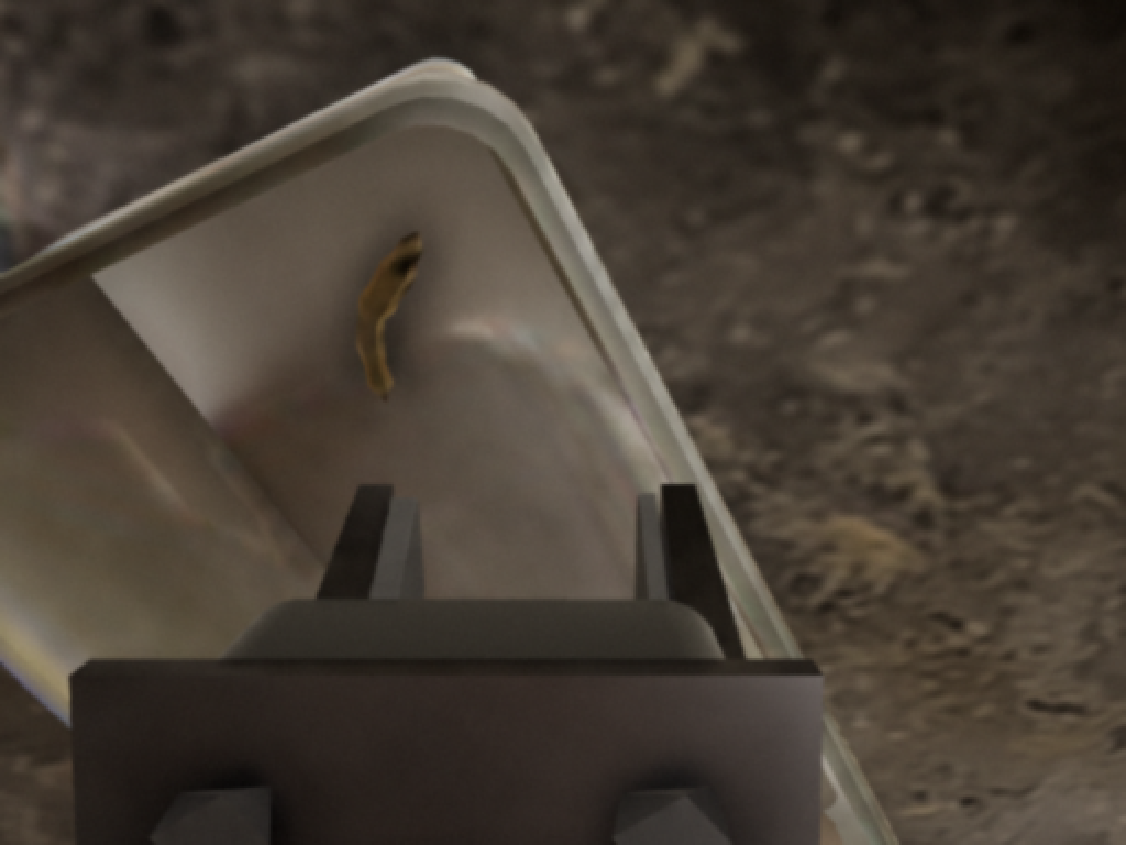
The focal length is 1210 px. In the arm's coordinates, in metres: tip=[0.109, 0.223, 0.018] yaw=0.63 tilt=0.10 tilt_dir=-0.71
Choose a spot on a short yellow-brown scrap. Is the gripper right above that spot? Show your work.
Short yellow-brown scrap: at (368, 339)
Going straight down, the gripper lands at: (528, 196)
Offset right in the picture ≈ -0.034 m
Offset up in the picture ≈ -0.040 m
Picture right, in the arm's axes = (cos(yaw), sin(yaw)) = (cos(0.63), sin(0.63)) = (0.808, 0.589)
Picture up, in the arm's axes = (-sin(yaw), cos(yaw)) = (-0.589, 0.808)
Move = offset right × picture right + offset up × picture up = -0.034 × (0.808, 0.589) + (-0.040) × (-0.589, 0.808) = (-0.004, -0.052) m
Goal = tip + move = (0.109, 0.223) + (-0.004, -0.052) = (0.105, 0.171) m
Length of the move = √((-0.004)² + (-0.052)²) = 0.052 m
Lined up (within 0.02 m)? 0.052 ≥ 0.02, so no
